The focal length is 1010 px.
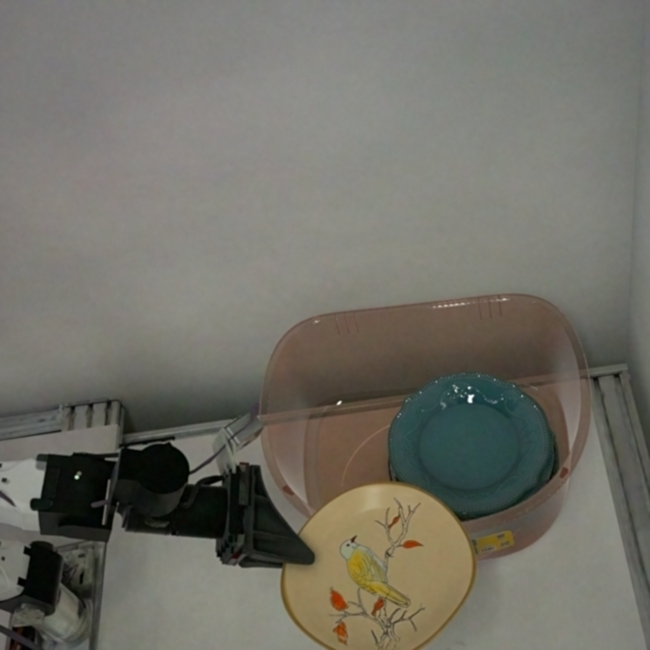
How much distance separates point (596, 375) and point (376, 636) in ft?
2.030

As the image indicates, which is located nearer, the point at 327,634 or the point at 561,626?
the point at 327,634

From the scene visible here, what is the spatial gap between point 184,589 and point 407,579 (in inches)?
16.23

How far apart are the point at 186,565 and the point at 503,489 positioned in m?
0.446

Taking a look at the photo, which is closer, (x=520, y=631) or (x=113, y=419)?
(x=520, y=631)

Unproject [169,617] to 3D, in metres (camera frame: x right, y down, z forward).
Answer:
(-0.208, 0.391, 1.346)

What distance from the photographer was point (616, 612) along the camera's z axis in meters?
1.229

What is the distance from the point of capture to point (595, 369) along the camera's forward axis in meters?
1.486

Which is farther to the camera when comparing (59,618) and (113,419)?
(113,419)

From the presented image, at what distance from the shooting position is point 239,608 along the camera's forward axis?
1.333m

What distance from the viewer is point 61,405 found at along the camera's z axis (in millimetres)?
1574

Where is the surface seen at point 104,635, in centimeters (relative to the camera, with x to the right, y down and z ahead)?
(-29.6, 41.6, 135.1)

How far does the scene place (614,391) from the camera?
1425 millimetres

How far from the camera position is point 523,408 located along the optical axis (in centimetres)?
135.5

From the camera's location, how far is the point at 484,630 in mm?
1250

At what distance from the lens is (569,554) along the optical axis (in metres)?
1.283

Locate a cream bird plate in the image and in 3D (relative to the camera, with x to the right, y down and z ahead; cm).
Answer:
(372, 557), at (5.2, 25.3, 110.0)

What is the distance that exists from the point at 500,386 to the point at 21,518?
659mm

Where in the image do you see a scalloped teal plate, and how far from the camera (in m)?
[497, 449], 1.338 m
